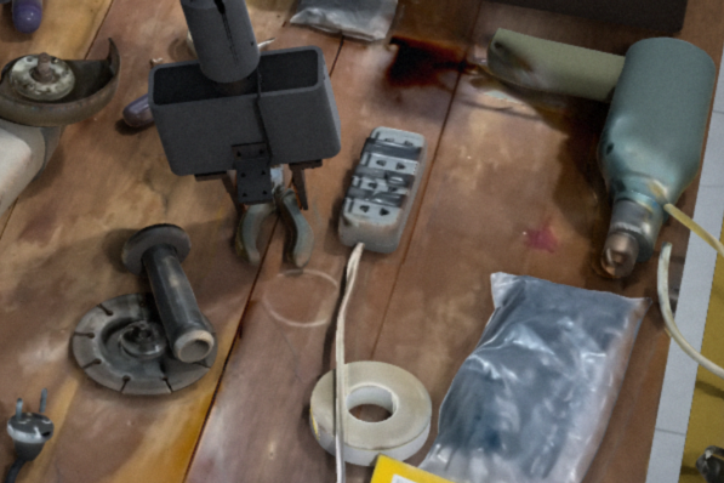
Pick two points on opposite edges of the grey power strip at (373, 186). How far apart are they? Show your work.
Real size ≈ 5.5 cm
Edge pixels: (350, 179), (414, 200)
Size in the image = √((414 − 350)² + (200 − 179)²) = 67 px
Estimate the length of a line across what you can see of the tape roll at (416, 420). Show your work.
Real size ≈ 6.6 cm
Edge pixels: (344, 413), (431, 413)
Size in the image = 431 − 344 = 87 px
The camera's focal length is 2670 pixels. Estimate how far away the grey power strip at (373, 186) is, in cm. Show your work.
Depth = focal length × real size / size in the image = 2670 × 5.5 / 67 = 219.2 cm
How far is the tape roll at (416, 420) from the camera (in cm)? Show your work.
Depth = focal length × real size / size in the image = 2670 × 6.6 / 87 = 202.6 cm
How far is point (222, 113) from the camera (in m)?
2.060
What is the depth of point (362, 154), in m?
2.231
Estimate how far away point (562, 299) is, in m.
2.112
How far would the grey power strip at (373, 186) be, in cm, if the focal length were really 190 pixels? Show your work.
Depth = focal length × real size / size in the image = 190 × 5.5 / 67 = 15.6 cm
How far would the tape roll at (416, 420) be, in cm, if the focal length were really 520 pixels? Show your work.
Depth = focal length × real size / size in the image = 520 × 6.6 / 87 = 39.4 cm
